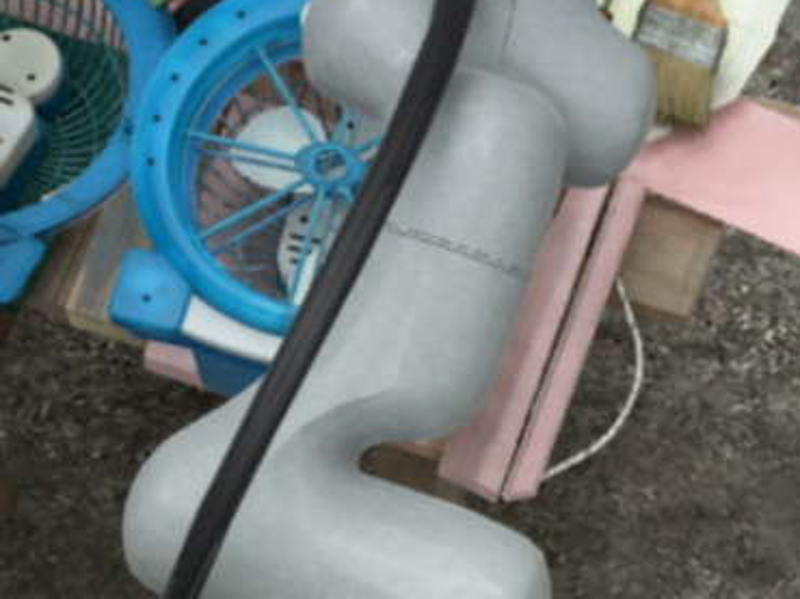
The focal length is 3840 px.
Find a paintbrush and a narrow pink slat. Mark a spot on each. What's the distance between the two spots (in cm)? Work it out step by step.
Paintbrush: at (677, 46), depth ≈ 283.0 cm
Narrow pink slat: at (584, 312), depth ≈ 274.9 cm
Gap in the image plane ≈ 20.7 cm
Depth gap = 283.0 - 274.9 = 8.1 cm
Straight-line distance = √(gap in the image plane² + depth gap²) = √(20.7² + 8.1²) = 22.2 cm
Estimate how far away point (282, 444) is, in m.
2.216
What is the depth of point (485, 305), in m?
2.232
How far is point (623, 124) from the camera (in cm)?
233.9
